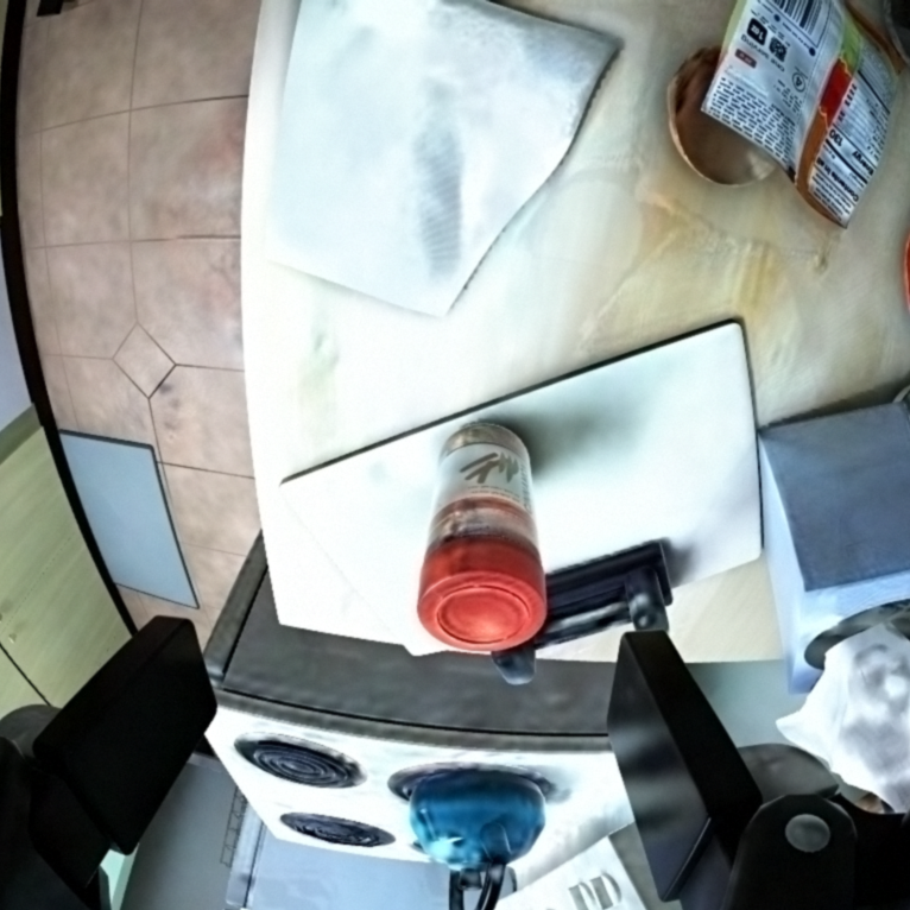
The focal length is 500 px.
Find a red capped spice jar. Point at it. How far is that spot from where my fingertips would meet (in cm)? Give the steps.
Where the fingertips would meet: at (401, 656), depth ~ 8.3 cm
Red capped spice jar: at (471, 505), depth ~ 21.9 cm
Ahead = object depth - fingertip depth = 21.9 - 8.3 = 13.6 cm
Right of the fingertips ~ 1.2 cm
Down from the fingertips ~ -1.4 cm
Straight-line distance = sqrt(ahead**2 + right**2 + down**2) = sqrt(13.6**2 + 1.2**2 + (-1.4)**2) = 13.7 cm
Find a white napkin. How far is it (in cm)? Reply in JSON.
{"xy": [356, 188], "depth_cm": 21.2}
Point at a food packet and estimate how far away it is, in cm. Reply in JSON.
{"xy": [765, 74], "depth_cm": 14.3}
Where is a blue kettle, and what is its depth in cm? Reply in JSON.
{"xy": [454, 828], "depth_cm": 48.8}
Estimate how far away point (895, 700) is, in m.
0.15
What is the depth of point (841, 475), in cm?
22.6
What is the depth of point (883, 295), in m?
0.23
